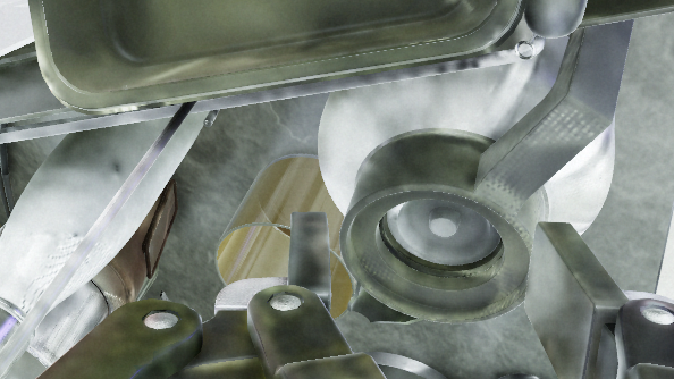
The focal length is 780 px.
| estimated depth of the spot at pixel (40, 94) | 17.3in |
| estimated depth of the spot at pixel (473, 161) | 14.5in |
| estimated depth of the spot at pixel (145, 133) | 19.2in |
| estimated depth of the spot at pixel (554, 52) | 15.6in |
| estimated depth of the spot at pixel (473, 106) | 15.0in |
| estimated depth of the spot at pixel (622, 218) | 21.6in |
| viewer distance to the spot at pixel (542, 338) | 6.2in |
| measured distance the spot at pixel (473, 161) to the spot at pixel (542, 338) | 8.5in |
